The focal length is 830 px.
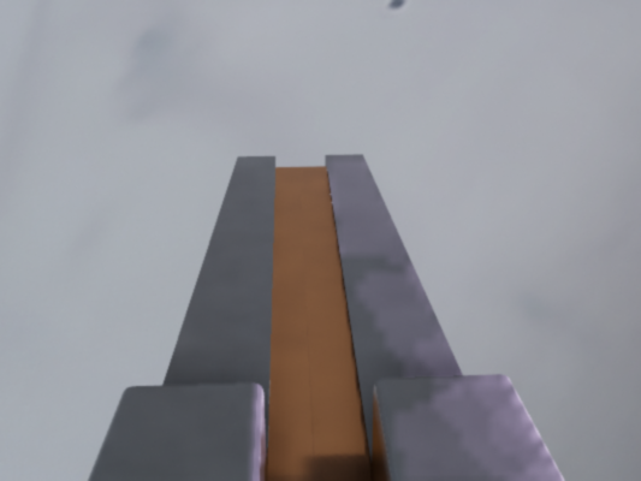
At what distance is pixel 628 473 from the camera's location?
0.206 meters

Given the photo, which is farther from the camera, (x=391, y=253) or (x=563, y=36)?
(x=563, y=36)

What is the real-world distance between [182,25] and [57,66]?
32mm

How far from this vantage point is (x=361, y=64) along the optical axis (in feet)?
0.653

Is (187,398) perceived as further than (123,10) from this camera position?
No

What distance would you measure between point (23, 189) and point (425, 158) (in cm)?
10.0

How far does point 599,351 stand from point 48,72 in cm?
15.2

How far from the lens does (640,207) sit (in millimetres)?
199

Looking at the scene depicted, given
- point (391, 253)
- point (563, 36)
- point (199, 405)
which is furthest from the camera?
point (563, 36)

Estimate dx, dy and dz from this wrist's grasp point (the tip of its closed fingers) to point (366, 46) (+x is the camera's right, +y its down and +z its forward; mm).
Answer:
(13, -46, 114)

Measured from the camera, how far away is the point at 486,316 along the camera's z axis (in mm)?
203

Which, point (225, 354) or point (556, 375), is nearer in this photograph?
point (225, 354)

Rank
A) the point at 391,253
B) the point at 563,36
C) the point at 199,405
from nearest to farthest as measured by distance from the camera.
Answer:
the point at 199,405
the point at 391,253
the point at 563,36

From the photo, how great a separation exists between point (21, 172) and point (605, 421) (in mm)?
158

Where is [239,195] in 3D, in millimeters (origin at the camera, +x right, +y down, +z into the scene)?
(-7, -4, 72)

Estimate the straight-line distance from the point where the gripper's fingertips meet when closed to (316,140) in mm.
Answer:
119

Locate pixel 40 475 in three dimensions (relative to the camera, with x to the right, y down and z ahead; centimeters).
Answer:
(-7.2, 6.1, 21.4)

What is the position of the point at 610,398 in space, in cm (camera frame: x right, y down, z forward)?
(7.2, 3.9, 20.4)

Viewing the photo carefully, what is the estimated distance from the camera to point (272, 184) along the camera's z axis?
0.074m

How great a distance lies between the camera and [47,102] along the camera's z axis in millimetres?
204

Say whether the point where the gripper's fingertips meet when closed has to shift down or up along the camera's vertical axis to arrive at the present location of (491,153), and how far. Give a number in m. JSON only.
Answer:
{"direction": "up", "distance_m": 0.020}

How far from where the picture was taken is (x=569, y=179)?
199 mm

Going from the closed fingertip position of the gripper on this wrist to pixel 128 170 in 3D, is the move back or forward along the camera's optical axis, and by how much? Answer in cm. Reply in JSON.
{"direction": "forward", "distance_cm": 12.0}

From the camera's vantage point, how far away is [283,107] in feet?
0.659

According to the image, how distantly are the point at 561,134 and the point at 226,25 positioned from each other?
0.278 feet

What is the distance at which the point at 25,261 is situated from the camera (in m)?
0.208

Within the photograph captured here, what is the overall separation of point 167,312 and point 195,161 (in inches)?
1.51
